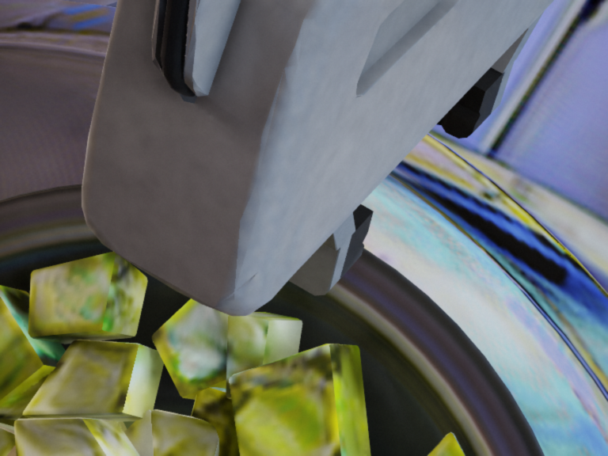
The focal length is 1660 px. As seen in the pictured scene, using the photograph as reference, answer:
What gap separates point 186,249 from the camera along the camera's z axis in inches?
10.91

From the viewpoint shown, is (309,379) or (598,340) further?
(598,340)

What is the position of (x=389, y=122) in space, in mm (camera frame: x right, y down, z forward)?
(15, -19, 299)

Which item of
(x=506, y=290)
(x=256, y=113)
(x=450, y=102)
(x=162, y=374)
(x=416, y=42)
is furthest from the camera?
(x=506, y=290)

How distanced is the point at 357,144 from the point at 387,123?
1.2cm

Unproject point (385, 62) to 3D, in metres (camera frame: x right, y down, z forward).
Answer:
(0.014, -0.029, 0.285)

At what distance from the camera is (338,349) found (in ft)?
1.35

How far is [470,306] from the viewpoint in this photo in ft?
1.70

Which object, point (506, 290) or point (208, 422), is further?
point (506, 290)

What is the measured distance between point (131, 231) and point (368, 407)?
182 mm

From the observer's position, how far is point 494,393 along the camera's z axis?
0.40 m

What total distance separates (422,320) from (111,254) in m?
0.09

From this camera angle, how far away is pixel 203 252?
275 millimetres

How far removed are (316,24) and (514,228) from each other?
1.046ft

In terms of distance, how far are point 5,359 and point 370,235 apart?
14.3cm

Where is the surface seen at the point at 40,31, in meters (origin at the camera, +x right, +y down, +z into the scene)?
(-0.096, -0.072, 0.605)

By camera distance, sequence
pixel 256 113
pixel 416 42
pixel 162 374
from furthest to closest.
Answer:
pixel 162 374
pixel 416 42
pixel 256 113

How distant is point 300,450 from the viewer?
407 mm

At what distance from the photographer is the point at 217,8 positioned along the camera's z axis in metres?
0.24

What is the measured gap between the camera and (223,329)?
0.43 metres

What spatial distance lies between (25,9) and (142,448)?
23.5 cm

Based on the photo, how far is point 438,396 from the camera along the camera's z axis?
1.336ft
